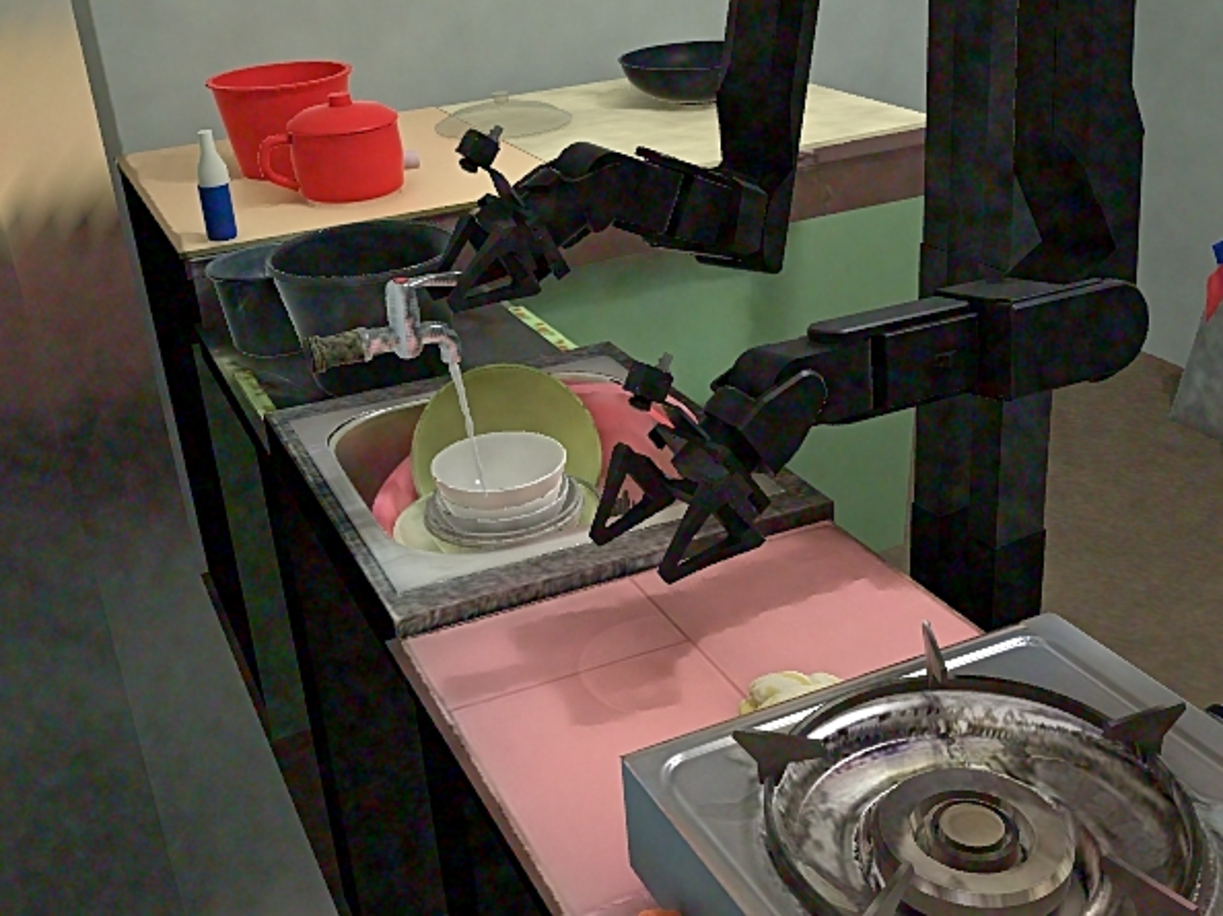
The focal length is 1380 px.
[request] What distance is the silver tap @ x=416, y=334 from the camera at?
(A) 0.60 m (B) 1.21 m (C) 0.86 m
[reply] (B) 1.21 m
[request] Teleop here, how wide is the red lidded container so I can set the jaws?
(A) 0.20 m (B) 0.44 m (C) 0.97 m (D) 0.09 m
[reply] (A) 0.20 m
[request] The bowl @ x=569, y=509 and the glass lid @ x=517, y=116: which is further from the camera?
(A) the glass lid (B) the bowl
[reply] (A) the glass lid
